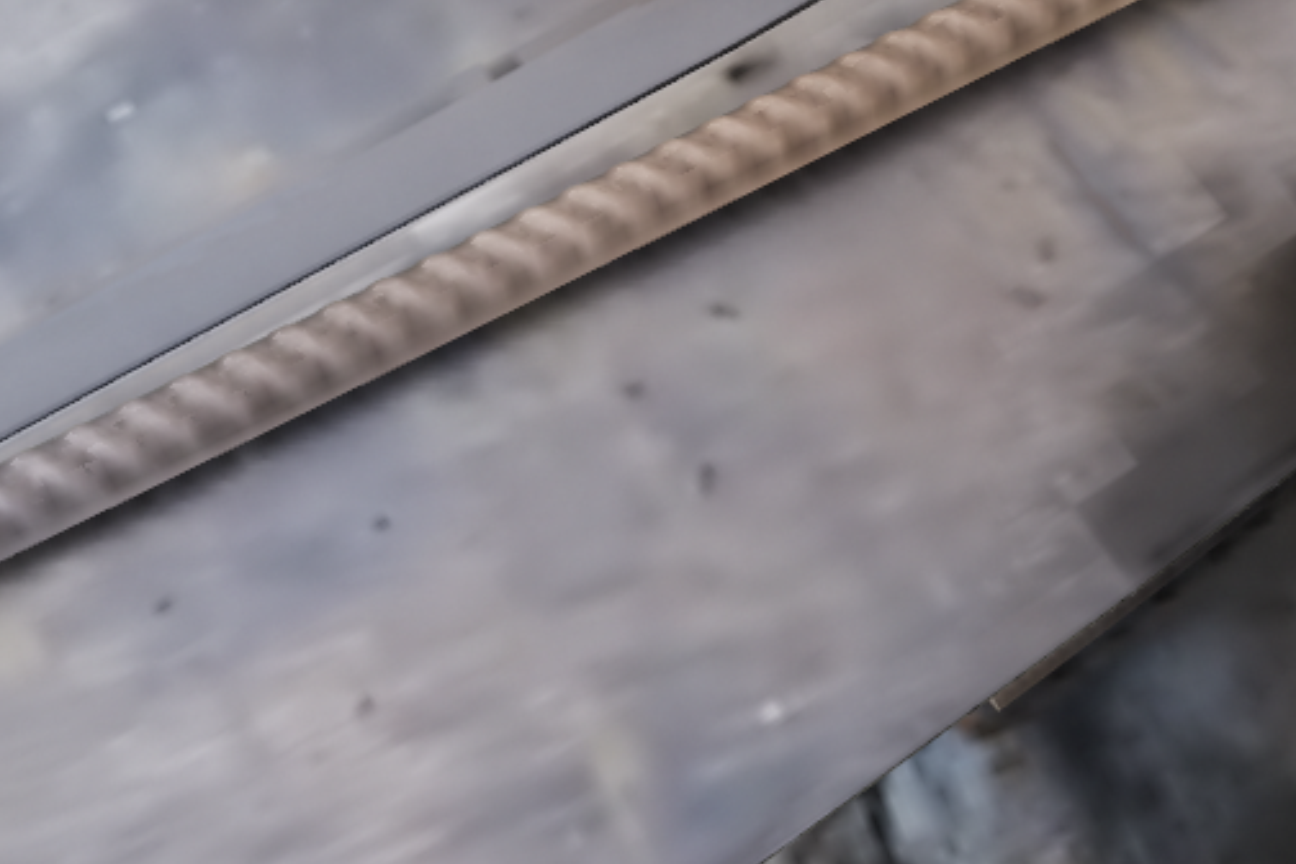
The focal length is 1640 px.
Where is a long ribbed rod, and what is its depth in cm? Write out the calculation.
Position in the image: (214, 407)
Edge pixels: (593, 177), (629, 251)
Span in the image = sqrt((629 - 593)**2 + (251 - 177)**2) = 82 px
Real span ~ 1.2 cm
Distance = focal length * real span / span in the image = 1640 * 1.2 / 82 = 24.0 cm
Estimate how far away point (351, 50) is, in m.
0.265
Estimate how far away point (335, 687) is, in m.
0.224
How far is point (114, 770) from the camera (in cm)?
21.9
